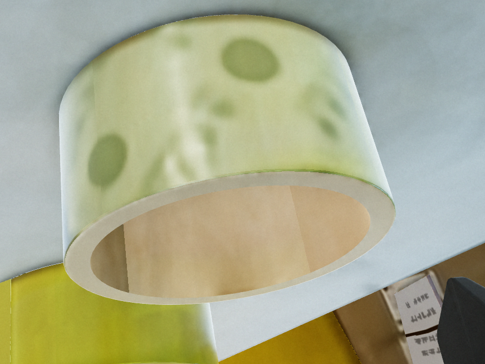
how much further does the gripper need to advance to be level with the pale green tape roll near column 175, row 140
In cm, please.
The pale green tape roll near column 175, row 140: 4.3 cm.

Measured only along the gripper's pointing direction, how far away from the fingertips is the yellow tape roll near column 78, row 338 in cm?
Roughly 11.3 cm ahead of the tips.

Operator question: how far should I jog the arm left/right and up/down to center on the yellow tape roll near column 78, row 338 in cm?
4.3 cm to the left and 12.0 cm down, roughly.

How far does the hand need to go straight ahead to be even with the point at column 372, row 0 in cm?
Still 7.8 cm.

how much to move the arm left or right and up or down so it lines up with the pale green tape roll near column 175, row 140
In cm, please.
Just 0.2 cm to the left and 1.2 cm up.

